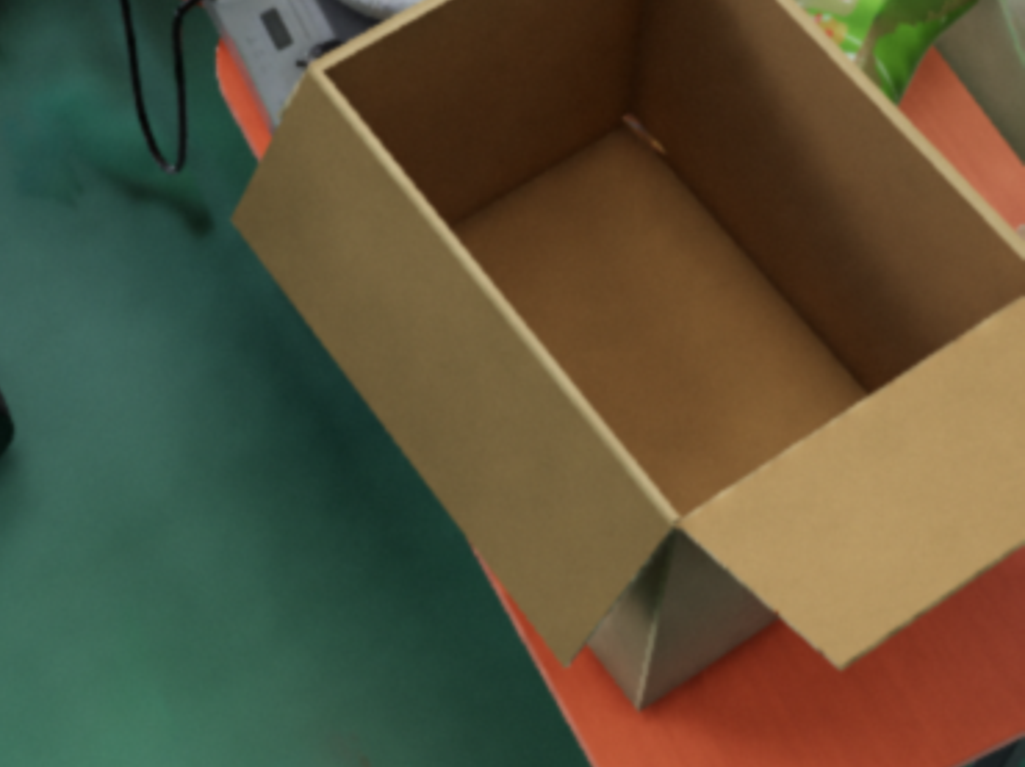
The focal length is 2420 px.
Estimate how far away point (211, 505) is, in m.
2.594
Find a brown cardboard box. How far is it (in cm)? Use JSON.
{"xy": [696, 469], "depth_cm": 179.4}
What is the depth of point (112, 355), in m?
2.696
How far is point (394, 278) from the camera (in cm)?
158.2
